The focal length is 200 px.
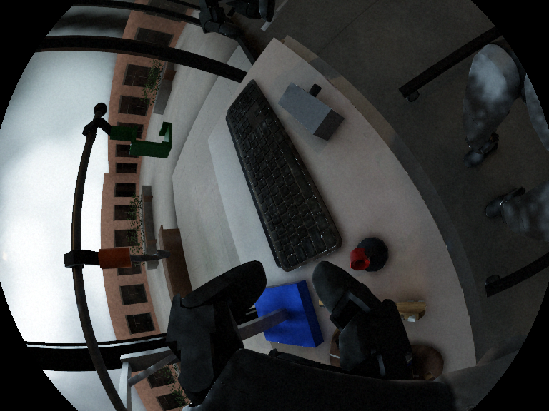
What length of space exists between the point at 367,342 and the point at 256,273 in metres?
0.069

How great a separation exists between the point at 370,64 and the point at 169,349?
54.61 inches

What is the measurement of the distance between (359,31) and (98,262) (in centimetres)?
155.0

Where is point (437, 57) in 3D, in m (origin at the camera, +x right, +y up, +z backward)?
(0.828, 0.756, -0.541)

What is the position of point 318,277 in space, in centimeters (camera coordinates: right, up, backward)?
(2.7, -4.4, -11.2)

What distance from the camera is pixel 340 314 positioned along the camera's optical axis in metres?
0.096

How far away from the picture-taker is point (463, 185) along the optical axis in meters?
0.562

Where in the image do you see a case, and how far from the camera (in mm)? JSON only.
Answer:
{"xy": [300, 105], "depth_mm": 264}

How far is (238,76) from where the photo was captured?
3.678ft

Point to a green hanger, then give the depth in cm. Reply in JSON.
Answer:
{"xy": [166, 130], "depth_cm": 16.8}

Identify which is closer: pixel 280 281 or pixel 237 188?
pixel 280 281

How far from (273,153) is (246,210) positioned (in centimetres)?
14.8

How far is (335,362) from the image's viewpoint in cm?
24.2

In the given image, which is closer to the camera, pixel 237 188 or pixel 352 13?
pixel 237 188

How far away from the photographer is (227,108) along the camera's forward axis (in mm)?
514

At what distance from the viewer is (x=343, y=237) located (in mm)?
259

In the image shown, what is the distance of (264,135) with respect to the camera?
14.35 inches

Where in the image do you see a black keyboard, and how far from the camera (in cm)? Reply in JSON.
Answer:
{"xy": [274, 173], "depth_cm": 34.3}

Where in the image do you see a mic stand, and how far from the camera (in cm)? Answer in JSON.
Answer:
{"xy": [364, 255], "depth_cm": 19.1}

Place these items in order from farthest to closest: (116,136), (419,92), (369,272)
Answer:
(419,92)
(369,272)
(116,136)

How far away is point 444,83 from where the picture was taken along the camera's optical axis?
1.812 feet
